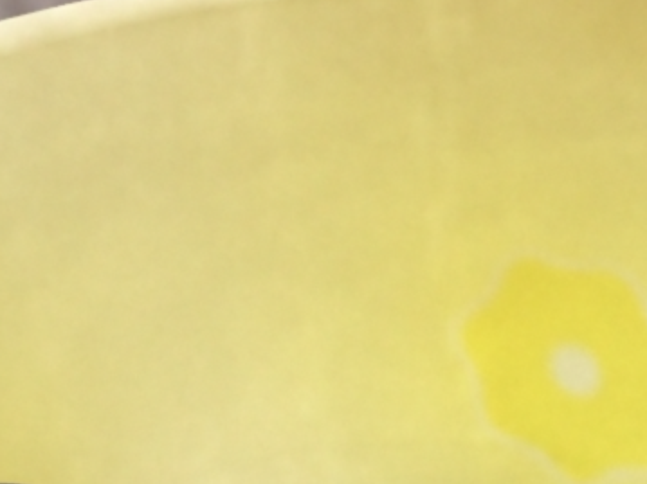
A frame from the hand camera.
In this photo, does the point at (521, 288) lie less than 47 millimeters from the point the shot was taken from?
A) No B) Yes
A
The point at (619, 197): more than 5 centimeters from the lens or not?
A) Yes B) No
A
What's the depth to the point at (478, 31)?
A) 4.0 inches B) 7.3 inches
A
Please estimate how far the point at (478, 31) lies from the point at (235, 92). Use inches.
0.7 inches
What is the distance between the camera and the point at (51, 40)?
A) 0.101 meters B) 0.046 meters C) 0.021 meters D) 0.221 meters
A
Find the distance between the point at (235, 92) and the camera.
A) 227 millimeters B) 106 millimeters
B
